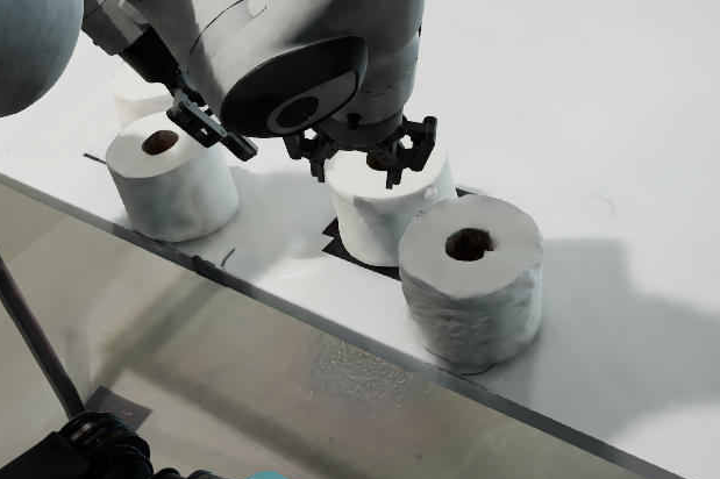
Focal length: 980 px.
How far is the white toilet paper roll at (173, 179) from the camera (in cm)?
116.7
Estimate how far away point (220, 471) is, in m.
1.796
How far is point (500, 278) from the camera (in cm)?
86.0
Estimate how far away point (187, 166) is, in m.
1.077
